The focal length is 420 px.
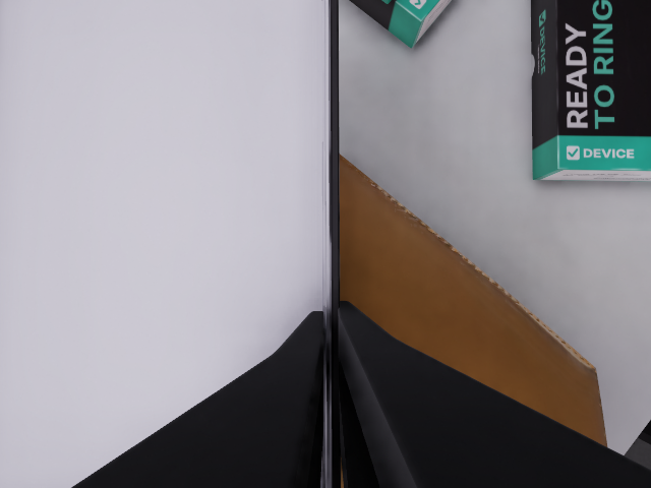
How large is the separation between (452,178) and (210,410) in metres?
0.342

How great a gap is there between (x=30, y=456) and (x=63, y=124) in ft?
0.278

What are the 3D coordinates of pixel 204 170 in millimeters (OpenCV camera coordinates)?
(-32, -19, 110)

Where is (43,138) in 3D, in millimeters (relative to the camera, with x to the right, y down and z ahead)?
(-74, -28, 110)

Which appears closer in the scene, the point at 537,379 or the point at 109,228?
the point at 109,228

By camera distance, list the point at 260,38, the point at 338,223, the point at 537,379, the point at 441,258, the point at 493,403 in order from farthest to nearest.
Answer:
the point at 441,258
the point at 537,379
the point at 260,38
the point at 338,223
the point at 493,403

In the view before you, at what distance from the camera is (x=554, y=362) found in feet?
0.923

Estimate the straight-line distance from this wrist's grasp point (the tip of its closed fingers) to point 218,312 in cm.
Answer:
2.9

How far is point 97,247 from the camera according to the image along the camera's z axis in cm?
10.8

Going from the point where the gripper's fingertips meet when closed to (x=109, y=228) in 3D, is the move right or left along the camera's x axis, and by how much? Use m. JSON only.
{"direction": "left", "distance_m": 0.057}

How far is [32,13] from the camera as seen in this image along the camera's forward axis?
0.113m

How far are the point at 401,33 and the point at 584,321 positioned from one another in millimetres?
284

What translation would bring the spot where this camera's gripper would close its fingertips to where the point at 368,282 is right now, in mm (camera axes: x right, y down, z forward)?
(23, 0, 127)

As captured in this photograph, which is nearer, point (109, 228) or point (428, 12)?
point (109, 228)

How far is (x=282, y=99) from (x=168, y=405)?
0.275ft

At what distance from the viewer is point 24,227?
0.108 meters

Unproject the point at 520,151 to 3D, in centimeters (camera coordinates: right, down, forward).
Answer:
(16.5, -7.8, 36.1)

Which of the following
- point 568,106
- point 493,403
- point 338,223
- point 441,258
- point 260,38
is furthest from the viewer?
point 568,106

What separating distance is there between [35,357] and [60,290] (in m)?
0.018

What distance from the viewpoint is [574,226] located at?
0.357 meters

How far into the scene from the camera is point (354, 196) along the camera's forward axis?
11.26 inches

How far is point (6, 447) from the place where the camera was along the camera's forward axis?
0.342 feet

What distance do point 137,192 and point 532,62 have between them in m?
0.366

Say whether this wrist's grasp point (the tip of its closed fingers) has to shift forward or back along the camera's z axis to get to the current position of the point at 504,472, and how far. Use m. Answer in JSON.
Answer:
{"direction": "back", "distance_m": 0.073}

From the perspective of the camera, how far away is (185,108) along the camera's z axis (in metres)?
0.111

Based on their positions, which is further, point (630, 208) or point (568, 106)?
point (630, 208)

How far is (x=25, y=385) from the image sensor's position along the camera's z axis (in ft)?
0.346
